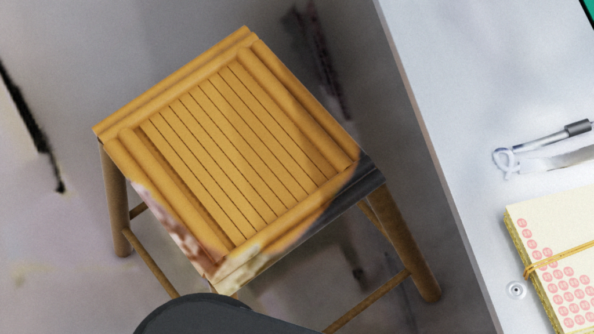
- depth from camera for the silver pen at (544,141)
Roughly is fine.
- I'd estimate 1.3 meters.
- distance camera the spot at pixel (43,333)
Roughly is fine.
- Roughly 2.1 meters.
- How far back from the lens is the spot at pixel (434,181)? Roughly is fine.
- Approximately 2.1 meters.
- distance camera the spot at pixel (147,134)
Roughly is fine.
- That's 1.7 meters.
